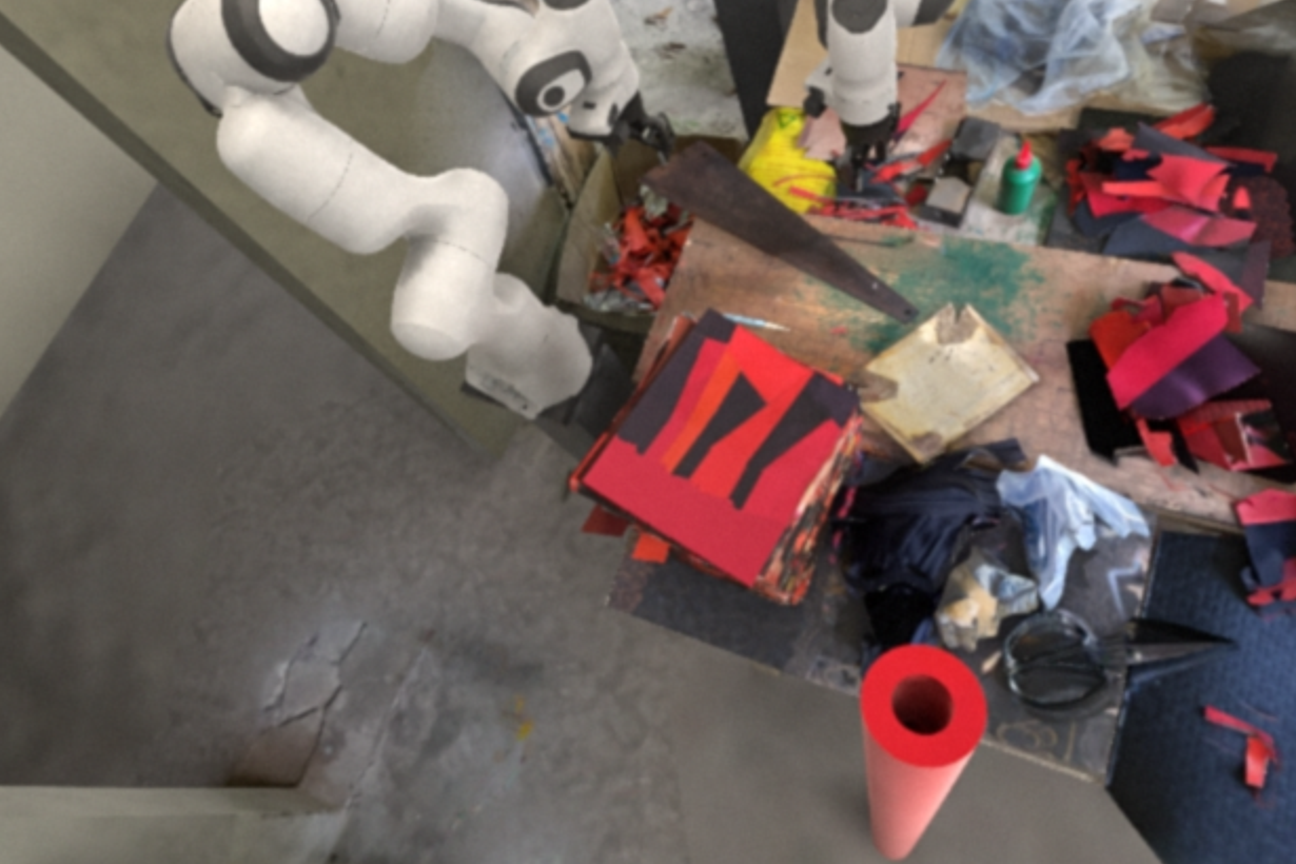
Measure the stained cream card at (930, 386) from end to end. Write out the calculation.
Actual size ≈ 21.3 cm
Edges: (879, 425), (998, 337)
Apparent size = √((998 − 879)² + (425 − 337)²) = 148 px
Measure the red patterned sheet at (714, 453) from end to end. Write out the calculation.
Actual size ≈ 26.4 cm
Edges: (666, 535), (777, 350)
Apparent size = √((777 − 666)² + (535 − 350)²) = 216 px
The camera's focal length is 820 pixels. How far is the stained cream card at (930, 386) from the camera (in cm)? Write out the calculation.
Depth = focal length × actual size ÷ apparent size = 820 × 21.3 ÷ 148 = 118.0 cm
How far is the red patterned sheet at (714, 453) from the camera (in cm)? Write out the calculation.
Depth = focal length × actual size ÷ apparent size = 820 × 26.4 ÷ 216 = 100.2 cm
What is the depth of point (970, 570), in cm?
105.9
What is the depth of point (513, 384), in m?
1.26
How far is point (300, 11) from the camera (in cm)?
76.4
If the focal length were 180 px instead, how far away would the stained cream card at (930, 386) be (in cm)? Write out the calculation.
Depth = focal length × actual size ÷ apparent size = 180 × 21.3 ÷ 148 = 25.9 cm
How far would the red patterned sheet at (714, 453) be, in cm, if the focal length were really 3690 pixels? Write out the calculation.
Depth = focal length × actual size ÷ apparent size = 3690 × 26.4 ÷ 216 = 451.0 cm
